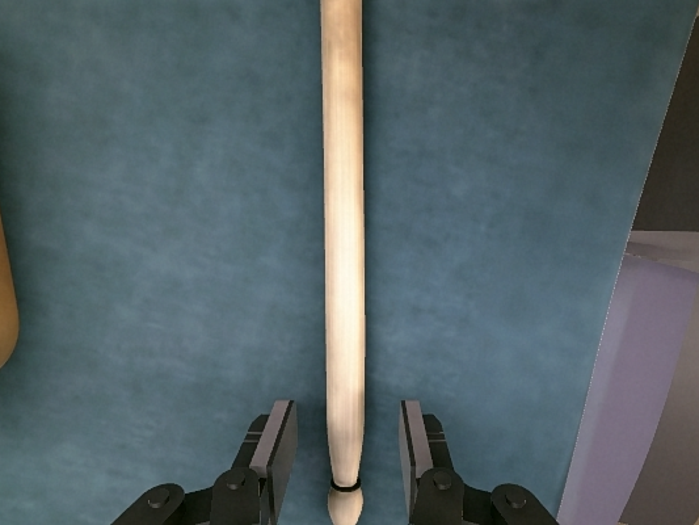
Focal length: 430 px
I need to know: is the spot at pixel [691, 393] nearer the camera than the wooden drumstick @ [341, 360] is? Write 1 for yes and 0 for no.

0

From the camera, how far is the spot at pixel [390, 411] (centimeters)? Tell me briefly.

Close to 17.8cm.

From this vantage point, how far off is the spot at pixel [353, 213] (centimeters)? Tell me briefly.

Approximately 15.9cm.

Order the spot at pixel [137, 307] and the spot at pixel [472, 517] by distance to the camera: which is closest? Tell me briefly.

Looks like the spot at pixel [472, 517].

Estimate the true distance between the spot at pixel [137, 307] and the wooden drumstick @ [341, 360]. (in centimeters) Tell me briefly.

Roughly 8.8cm in a straight line.

